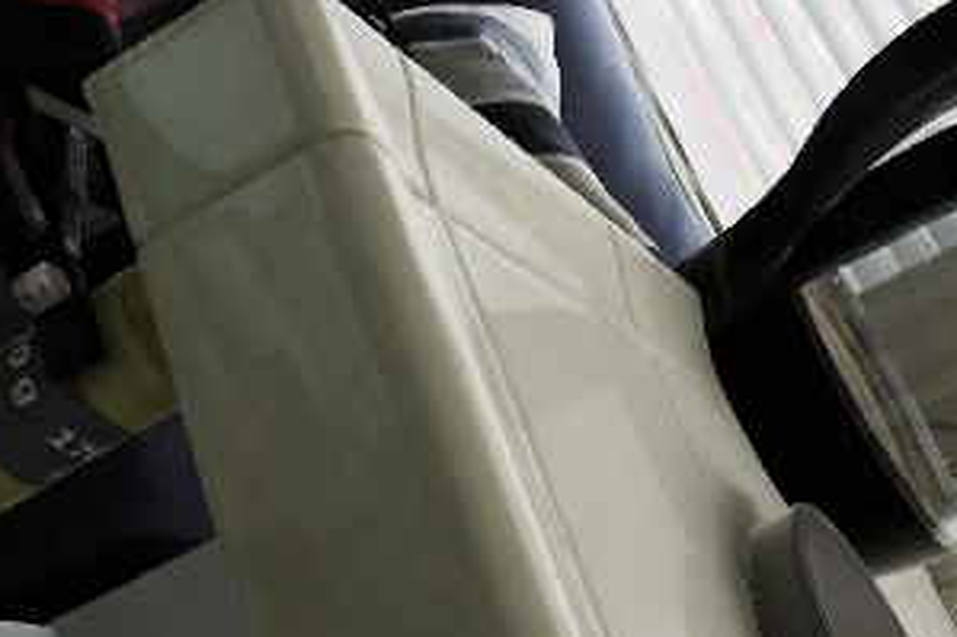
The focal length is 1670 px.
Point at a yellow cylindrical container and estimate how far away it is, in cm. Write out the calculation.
Position in the image: (30, 420)
Endpoints: (9, 342), (80, 463)
Span in pixels = √((80 - 9)² + (463 - 342)²) = 140 px
True span ≈ 5.2 cm
Depth = focal length · true span / span in pixels = 1670 · 5.2 / 140 = 62.0 cm
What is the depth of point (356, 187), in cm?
36.9
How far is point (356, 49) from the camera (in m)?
0.410
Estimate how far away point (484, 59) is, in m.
1.307
